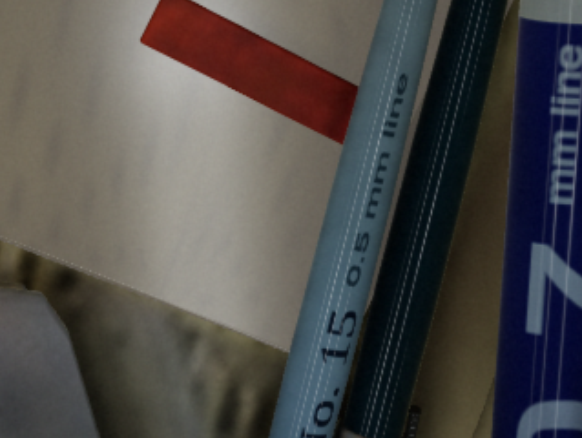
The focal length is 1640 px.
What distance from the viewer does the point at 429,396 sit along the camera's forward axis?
0.24 metres

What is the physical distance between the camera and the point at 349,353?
0.22 metres

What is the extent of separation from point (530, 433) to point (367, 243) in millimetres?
66

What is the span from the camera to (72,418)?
223 mm

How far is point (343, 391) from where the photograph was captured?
0.744 feet

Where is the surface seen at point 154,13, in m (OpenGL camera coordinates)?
(-0.018, 0.027, -0.218)

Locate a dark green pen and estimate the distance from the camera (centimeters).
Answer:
[416,280], 22.3 centimeters

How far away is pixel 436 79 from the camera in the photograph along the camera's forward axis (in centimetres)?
21.9

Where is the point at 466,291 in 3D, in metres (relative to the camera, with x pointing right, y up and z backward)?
(0.025, -0.010, -0.232)

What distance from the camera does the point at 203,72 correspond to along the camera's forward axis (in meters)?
0.22

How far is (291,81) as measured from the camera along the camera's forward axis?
0.22 m

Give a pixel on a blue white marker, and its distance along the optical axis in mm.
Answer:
(581,15), 148 mm

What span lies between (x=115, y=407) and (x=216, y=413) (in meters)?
0.01

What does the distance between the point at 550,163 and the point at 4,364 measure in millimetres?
93

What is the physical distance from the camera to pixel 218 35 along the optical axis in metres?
0.22
